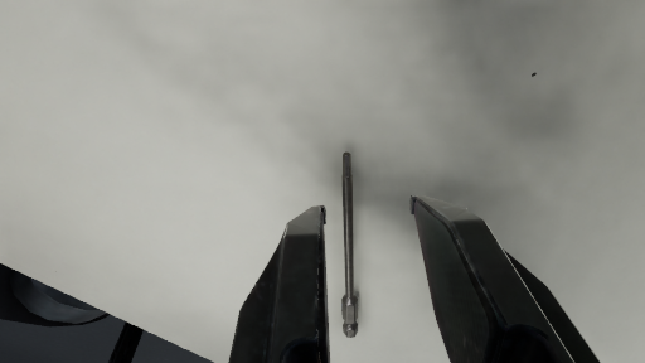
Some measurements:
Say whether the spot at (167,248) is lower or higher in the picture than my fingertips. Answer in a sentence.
The spot at (167,248) is lower in the picture.
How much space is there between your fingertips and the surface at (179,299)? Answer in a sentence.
Distance is 10.5 cm.
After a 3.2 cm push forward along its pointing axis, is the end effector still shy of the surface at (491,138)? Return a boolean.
false
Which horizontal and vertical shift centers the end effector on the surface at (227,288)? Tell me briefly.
Just 5.3 cm left and 6.0 cm down.
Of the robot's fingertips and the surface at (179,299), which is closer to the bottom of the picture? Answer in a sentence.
The surface at (179,299) is nearer the bottom of the picture than the robot's fingertips.
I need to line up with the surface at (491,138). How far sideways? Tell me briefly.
4.1 cm right, more or less.
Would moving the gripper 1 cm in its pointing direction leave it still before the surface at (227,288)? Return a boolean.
true
